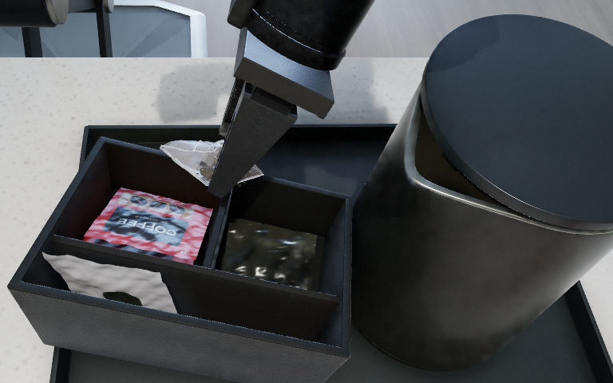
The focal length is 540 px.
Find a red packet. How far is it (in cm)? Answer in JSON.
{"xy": [179, 238], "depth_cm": 32.7}
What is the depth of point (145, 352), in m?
0.299
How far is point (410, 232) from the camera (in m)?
0.261
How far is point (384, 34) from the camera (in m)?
1.794
